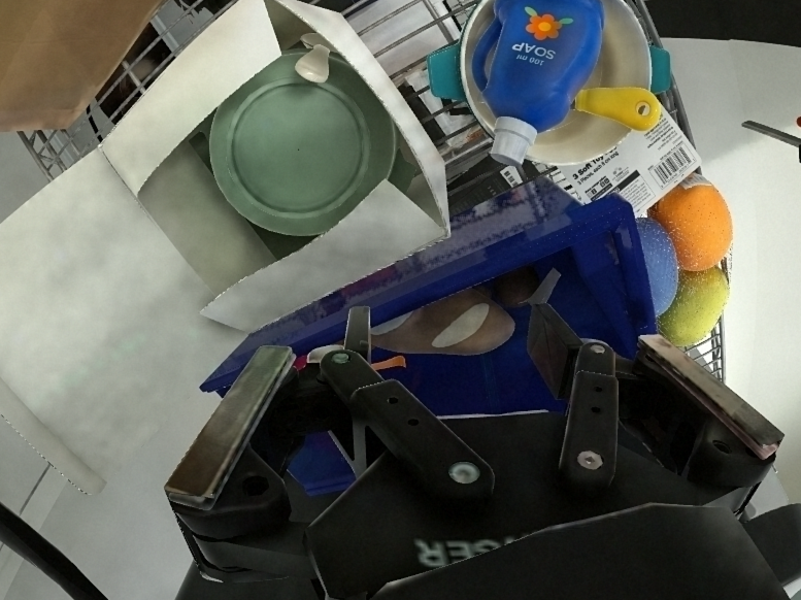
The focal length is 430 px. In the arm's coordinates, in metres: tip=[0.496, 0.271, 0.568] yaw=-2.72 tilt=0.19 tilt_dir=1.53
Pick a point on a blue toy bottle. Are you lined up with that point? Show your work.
Blue toy bottle: pixel (555, 61)
Spot straight below the gripper: (428, 121)
Gap right in the image ~ 0.061 m
Gap up in the image ~ 0.104 m
Image right, in the arm's axes = (cos(yaw), sin(yaw)) = (cos(-2.72), sin(-2.72)) = (-0.912, -0.409)
Image up, in the arm's axes = (-sin(yaw), cos(yaw)) = (0.409, -0.912)
Move = gap right * image right + gap up * image up = 0.061 * (-0.912, -0.409) + 0.104 * (0.409, -0.912) = (-0.013, -0.120) m
New position = tip + move = (0.496, 0.271) + (-0.013, -0.120) = (0.483, 0.151) m
Distance to move = sqrt((-0.013)**2 + (-0.120)**2) = 0.121 m
Lined up (within 0.02 m)? 0.121 >= 0.02, so no
